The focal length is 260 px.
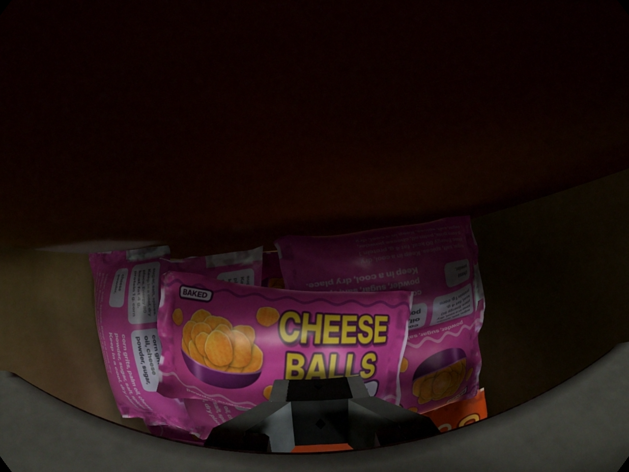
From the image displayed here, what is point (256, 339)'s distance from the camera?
104mm

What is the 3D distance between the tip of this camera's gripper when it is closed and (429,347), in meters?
0.085

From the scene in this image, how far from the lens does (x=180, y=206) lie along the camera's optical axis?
0.066 metres

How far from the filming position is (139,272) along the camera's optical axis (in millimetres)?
144

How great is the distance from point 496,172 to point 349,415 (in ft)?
0.263

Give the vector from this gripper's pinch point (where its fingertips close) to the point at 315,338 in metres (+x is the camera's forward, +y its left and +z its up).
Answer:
(0.023, 0.001, 0.013)

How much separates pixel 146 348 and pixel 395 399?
149 mm

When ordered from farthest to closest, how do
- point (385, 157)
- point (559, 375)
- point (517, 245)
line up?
point (517, 245), point (559, 375), point (385, 157)

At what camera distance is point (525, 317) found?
0.123m

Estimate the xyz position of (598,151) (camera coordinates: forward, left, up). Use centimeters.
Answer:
(3.8, -7.6, 2.3)

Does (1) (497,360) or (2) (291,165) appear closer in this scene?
(2) (291,165)

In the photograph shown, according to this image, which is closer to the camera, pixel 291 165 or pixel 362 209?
pixel 291 165

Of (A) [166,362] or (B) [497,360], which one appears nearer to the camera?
(A) [166,362]

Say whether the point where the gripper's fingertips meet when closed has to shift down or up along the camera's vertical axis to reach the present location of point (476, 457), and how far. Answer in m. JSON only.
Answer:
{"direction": "up", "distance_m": 0.023}

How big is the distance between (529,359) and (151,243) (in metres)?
0.241

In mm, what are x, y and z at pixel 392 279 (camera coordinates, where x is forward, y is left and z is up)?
(135, -42, -23)

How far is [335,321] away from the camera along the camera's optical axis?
0.362 ft

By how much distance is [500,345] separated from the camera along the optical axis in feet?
0.479

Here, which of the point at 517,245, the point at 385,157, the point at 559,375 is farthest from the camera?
the point at 517,245

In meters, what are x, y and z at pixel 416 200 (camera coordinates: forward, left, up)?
(0.093, -0.038, 0.013)

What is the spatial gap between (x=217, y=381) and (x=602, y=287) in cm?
18.3

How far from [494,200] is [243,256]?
0.454ft

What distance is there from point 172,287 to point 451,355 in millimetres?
163

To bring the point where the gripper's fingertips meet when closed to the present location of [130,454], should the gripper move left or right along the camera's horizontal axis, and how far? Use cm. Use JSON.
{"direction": "left", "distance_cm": 3.1}

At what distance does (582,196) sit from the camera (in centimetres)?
7.8

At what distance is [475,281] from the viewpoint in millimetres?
151

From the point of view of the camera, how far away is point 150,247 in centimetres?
15.1
